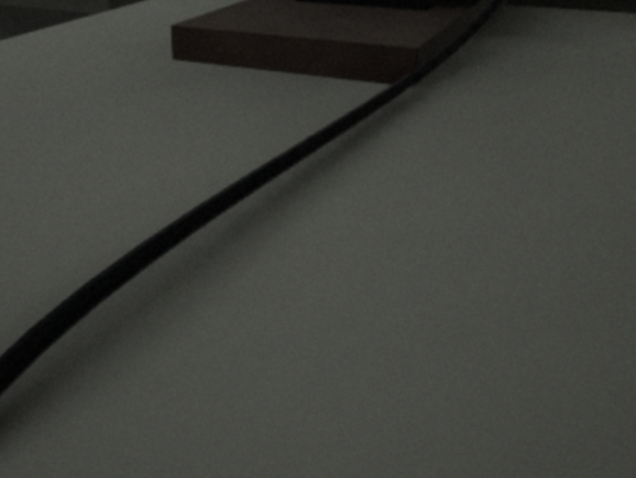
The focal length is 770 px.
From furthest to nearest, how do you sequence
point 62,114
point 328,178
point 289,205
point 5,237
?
point 62,114 → point 328,178 → point 289,205 → point 5,237

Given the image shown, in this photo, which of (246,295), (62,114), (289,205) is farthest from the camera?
(62,114)

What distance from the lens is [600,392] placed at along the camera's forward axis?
0.517 ft

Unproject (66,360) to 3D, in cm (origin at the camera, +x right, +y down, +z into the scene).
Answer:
(-5.3, 2.6, 16.0)

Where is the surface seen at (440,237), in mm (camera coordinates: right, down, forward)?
(34, -1, 216)

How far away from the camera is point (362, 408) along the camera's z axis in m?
0.150

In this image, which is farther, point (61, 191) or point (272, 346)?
point (61, 191)

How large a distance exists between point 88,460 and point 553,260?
12.8 centimetres

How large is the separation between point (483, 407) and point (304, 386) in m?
0.034

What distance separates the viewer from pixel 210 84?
35.3 centimetres

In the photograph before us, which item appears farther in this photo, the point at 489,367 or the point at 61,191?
the point at 61,191

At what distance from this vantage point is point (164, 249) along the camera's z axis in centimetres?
18.3

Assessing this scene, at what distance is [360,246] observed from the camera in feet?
0.689

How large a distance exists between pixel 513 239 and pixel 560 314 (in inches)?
1.51

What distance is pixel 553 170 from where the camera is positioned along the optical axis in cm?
26.3

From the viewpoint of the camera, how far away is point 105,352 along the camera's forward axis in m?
0.163

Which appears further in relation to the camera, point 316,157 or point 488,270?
point 316,157

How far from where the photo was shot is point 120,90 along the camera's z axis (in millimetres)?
342

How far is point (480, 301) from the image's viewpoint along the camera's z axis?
0.612 feet

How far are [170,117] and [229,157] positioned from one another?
5.2 centimetres

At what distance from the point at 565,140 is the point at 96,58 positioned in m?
0.240

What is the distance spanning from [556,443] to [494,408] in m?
0.013

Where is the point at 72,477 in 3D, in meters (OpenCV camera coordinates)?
(-0.042, 0.041, 0.131)
